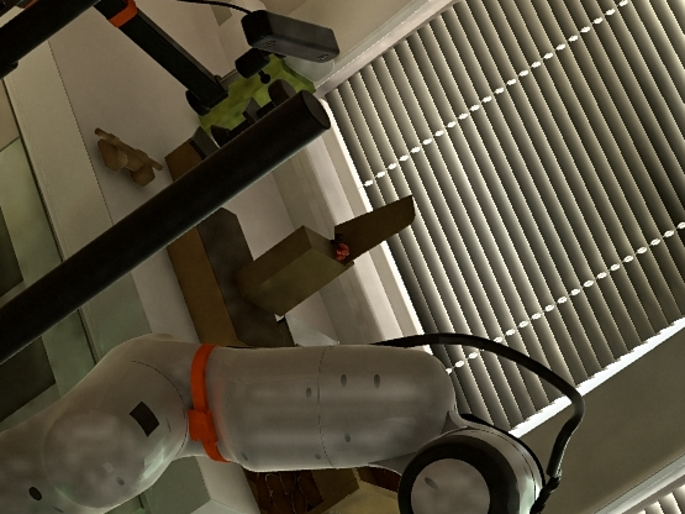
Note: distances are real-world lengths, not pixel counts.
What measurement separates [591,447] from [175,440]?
2.571 ft

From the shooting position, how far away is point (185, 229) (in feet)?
6.390

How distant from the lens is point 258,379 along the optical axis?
93.46 inches

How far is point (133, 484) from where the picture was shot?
234.5 centimetres

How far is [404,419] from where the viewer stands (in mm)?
2343

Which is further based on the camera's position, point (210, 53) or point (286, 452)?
point (210, 53)

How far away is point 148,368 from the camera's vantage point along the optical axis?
2428 millimetres

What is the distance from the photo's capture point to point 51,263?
3034 millimetres

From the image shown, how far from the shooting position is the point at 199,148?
315.3 cm

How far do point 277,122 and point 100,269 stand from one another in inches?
6.93

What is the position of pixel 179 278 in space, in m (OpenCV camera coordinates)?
(-0.183, 0.024, 3.015)

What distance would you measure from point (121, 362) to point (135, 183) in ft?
2.223

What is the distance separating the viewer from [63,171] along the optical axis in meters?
3.037

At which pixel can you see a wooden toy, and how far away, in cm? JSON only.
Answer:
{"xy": [137, 163], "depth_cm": 306.8}

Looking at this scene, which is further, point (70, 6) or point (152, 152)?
point (152, 152)

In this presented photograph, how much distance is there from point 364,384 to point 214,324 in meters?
0.638

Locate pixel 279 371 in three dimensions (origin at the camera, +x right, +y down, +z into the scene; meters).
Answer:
(-0.056, 0.101, 2.374)

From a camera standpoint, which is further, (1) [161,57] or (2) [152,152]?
(2) [152,152]
